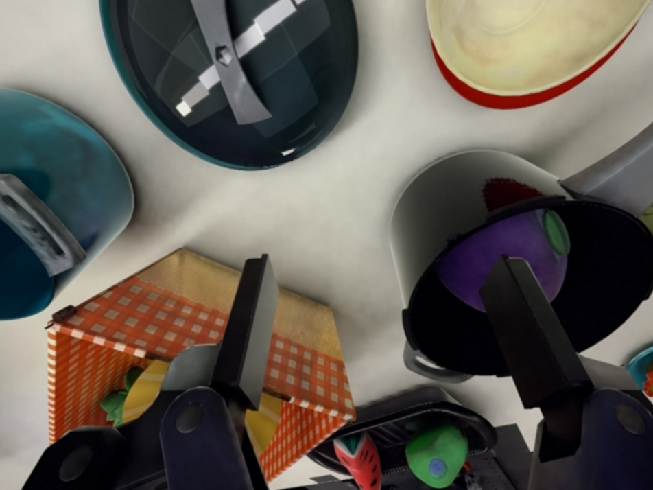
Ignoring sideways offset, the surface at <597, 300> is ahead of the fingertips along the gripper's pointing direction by 1.9 centimetres.
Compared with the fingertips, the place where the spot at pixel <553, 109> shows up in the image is higher.
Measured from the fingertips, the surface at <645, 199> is 11.5 centimetres away.
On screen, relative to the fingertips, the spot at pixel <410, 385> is lower.
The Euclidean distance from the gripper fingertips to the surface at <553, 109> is 15.1 centimetres.
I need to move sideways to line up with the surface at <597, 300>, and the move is 12.6 centimetres right.
